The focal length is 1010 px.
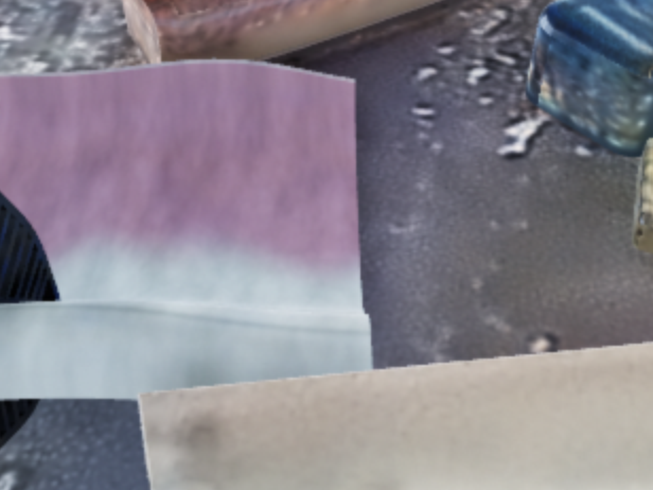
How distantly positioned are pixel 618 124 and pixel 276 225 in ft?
0.308

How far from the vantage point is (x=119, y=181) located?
0.252 metres

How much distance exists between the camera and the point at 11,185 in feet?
0.840

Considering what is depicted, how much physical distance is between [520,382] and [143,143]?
0.151 meters

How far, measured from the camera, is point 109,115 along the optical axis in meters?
0.264

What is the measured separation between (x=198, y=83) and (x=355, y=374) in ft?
0.473

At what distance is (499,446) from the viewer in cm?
13.0

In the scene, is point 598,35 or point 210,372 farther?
point 598,35

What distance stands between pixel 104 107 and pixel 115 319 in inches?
4.83

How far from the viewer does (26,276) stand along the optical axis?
0.173 m

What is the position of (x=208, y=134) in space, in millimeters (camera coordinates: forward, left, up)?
(261, 30, 28)

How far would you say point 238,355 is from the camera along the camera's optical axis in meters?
0.153

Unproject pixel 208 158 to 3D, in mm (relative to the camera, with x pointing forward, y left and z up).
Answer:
(258, 30, 22)

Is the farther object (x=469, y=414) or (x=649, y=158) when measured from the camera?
(x=649, y=158)

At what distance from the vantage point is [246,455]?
0.423 ft

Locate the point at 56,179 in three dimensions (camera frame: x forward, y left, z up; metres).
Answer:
(0.256, 0.067, 0.016)

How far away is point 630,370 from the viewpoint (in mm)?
138

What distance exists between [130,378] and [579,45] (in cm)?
16.0

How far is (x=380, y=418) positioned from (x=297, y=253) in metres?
0.103

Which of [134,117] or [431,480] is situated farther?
[134,117]

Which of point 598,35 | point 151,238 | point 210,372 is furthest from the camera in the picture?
point 598,35

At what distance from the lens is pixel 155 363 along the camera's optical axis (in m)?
0.151

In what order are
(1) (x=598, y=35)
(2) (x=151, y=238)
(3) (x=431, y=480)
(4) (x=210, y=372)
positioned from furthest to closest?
(1) (x=598, y=35) → (2) (x=151, y=238) → (4) (x=210, y=372) → (3) (x=431, y=480)
